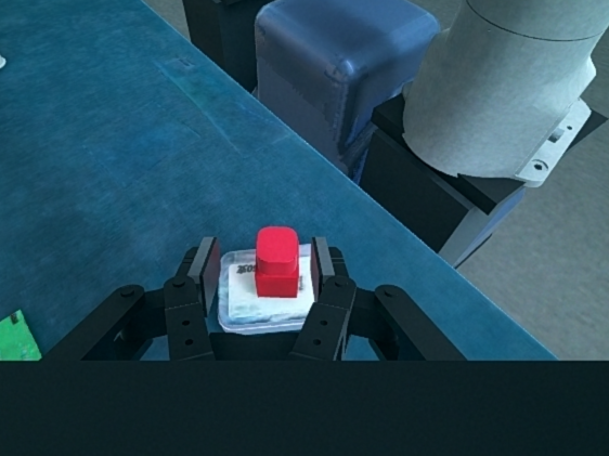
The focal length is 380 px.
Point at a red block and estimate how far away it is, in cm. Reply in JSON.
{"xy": [279, 271], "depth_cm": 26.0}
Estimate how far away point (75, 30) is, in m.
0.555
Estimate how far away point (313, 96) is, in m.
0.530
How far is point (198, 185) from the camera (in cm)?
39.5
